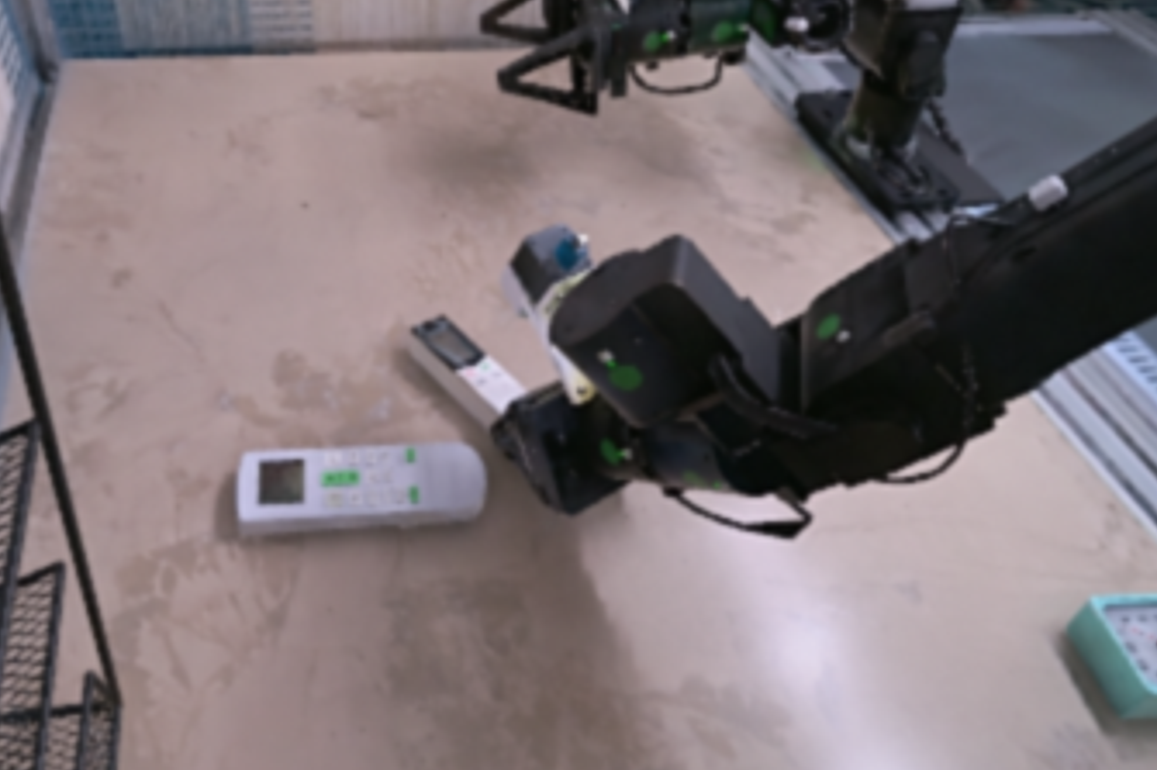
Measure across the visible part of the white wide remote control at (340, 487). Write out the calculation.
Physical size ~ 14.7 cm
Edges: (234, 493), (486, 481)
Size in pixels = sqrt((486 - 234)**2 + (493 - 481)**2) = 252 px
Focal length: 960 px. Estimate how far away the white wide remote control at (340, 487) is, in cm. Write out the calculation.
Distance from the camera = focal length * physical size / size in pixels = 960 * 14.7 / 252 = 56.0 cm
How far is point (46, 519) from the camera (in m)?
0.554
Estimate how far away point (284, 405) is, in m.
0.631
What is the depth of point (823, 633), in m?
0.535
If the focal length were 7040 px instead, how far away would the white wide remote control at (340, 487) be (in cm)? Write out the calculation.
Distance from the camera = focal length * physical size / size in pixels = 7040 * 14.7 / 252 = 410.7 cm
